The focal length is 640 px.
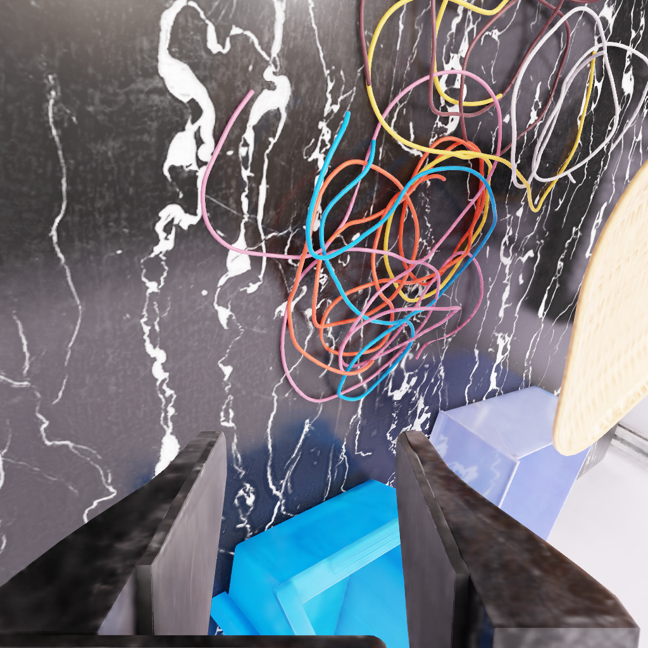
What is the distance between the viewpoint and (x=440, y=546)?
0.112 m

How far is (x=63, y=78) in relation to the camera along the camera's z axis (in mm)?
221

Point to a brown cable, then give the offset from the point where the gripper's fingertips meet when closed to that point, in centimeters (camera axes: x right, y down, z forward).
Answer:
(433, 28), offset (5.5, -18.4, 14.1)

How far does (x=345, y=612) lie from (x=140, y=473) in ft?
0.967

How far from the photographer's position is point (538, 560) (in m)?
0.105

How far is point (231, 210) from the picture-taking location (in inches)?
11.55

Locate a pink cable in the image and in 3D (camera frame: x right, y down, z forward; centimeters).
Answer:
(352, 331), at (1.6, 0.4, 36.8)

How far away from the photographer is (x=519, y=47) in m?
0.385

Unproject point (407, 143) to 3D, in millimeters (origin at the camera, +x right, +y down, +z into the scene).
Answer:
(44, -96, 341)

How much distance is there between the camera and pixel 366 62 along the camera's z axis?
30.5 centimetres

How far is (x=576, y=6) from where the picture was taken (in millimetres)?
406

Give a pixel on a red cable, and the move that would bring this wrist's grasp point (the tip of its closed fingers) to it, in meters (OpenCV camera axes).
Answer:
(289,308), offset (-0.016, -0.049, 0.174)

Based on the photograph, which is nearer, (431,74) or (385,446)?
(431,74)

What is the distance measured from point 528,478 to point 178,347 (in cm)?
45.8

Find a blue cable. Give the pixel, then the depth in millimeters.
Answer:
[342, 132], 285 millimeters

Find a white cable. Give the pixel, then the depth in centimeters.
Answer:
(533, 52), 35.8 centimeters

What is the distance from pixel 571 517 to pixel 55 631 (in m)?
0.864

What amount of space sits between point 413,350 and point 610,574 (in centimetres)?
50.4

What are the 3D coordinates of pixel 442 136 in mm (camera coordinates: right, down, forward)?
(69, -109, 372)

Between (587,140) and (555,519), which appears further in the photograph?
(555,519)

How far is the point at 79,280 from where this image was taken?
25.7 centimetres

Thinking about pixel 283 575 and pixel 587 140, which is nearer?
pixel 283 575
